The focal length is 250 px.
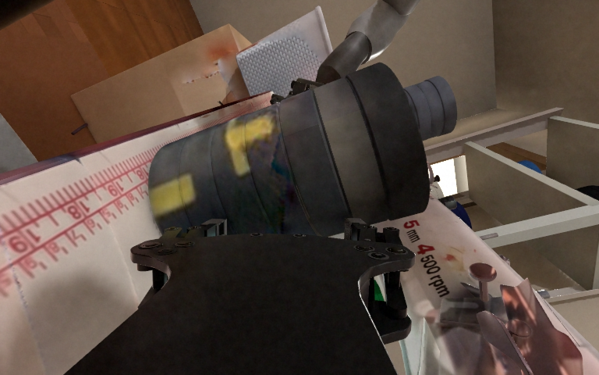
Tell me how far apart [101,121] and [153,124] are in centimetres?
21.7

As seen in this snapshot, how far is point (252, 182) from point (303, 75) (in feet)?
2.329

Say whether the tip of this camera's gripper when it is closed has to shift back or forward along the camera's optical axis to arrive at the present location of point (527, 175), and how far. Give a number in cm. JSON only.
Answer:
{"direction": "forward", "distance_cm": 76.6}

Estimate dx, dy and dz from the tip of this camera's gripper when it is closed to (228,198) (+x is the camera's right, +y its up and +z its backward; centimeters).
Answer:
(-3.6, 1.9, -0.4)

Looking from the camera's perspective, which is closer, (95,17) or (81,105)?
(81,105)

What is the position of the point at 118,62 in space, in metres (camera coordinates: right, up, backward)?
(-0.919, 0.630, -1.263)

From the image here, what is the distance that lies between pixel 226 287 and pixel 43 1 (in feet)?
1.231

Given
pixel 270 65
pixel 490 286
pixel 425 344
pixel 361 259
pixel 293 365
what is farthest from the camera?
pixel 270 65

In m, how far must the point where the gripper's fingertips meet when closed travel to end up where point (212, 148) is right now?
0.073

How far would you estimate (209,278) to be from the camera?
0.058m

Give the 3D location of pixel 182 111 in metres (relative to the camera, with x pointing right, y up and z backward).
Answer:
(-0.443, 0.289, -0.946)

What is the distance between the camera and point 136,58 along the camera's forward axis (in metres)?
1.410

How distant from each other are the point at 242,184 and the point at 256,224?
2.8cm

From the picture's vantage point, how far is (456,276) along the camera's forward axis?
0.167m

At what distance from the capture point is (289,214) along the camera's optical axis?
0.158 meters

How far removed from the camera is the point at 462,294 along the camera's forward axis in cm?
15.5

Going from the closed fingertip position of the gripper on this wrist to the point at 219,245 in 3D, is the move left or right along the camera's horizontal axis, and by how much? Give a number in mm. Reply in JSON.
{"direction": "left", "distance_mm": 18}

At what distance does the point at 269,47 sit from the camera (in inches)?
29.99

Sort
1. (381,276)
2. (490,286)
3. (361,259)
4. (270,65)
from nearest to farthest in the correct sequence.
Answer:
(361,259) → (490,286) → (381,276) → (270,65)

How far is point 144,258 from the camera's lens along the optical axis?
0.072 meters

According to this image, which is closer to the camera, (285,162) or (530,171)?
(285,162)

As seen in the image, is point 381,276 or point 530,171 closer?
point 381,276

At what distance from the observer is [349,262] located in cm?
6.9

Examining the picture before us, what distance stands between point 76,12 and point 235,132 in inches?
60.26

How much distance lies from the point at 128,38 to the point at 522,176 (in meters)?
2.014

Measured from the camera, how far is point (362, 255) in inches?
2.99

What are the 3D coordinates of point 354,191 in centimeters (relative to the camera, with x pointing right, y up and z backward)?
(3.3, -0.3, -14.9)
